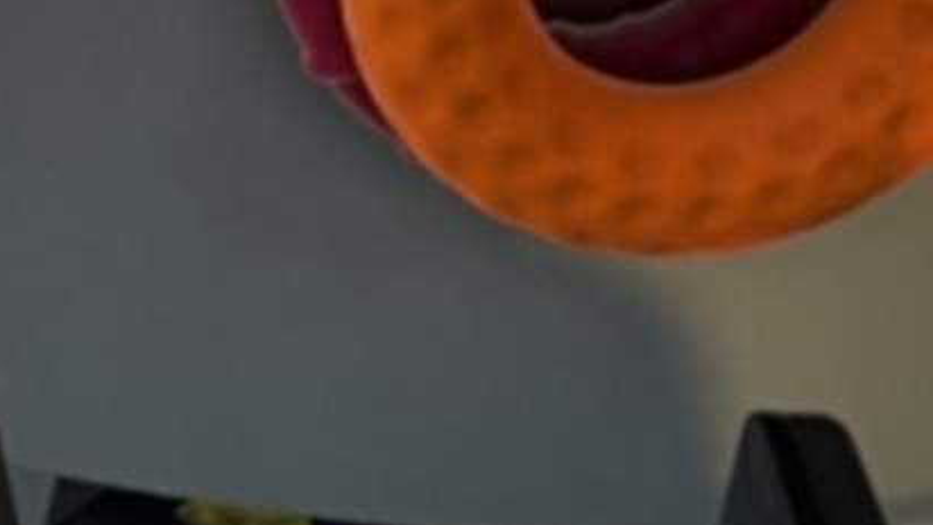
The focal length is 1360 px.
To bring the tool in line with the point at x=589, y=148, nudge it right.
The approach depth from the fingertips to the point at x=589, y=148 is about 2.9 inches.
